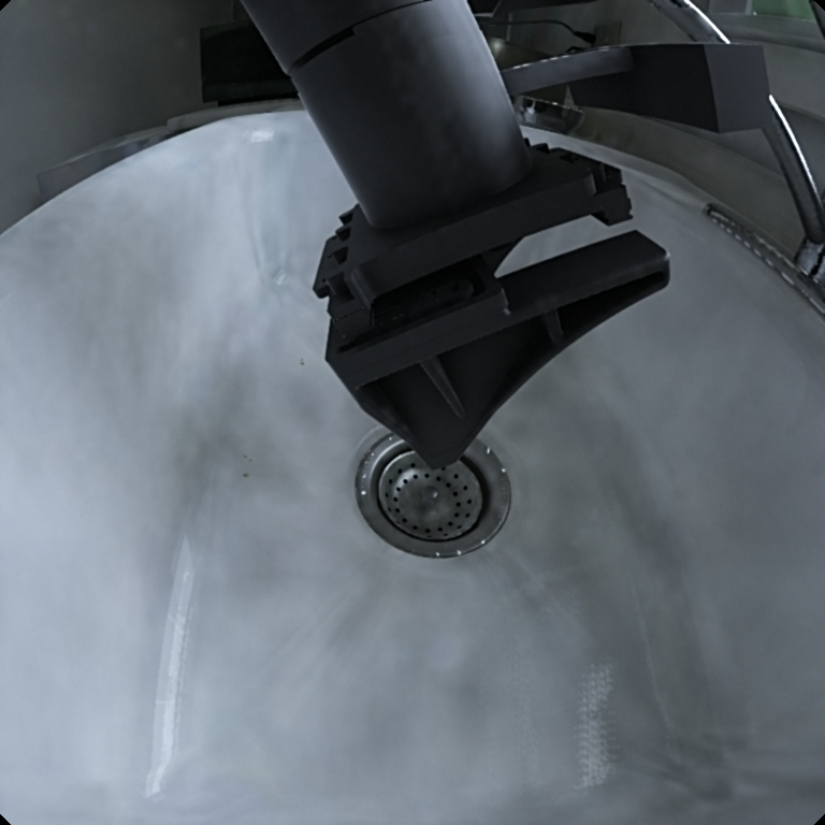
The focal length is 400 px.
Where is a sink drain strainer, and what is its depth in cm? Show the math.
Pixel: (405, 485)
Edges: (378, 487), (480, 507)
Size in pixels = √((480 - 378)² + (507 - 487)²) = 104 px
Physical size ≈ 7.9 cm
Distance from the camera = focal length × physical size / size in pixels = 400 × 7.9 / 104 = 30.4 cm
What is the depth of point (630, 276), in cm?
8.9
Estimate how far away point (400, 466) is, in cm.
31.3
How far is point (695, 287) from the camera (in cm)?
22.2
